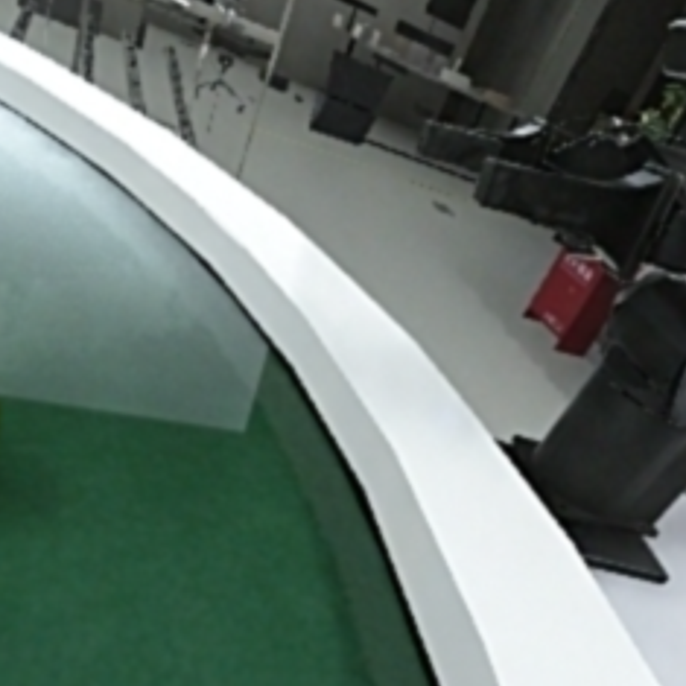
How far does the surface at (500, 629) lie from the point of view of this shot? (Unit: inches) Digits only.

9.3

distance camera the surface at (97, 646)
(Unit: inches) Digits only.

8.4

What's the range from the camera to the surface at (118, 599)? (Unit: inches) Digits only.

9.2

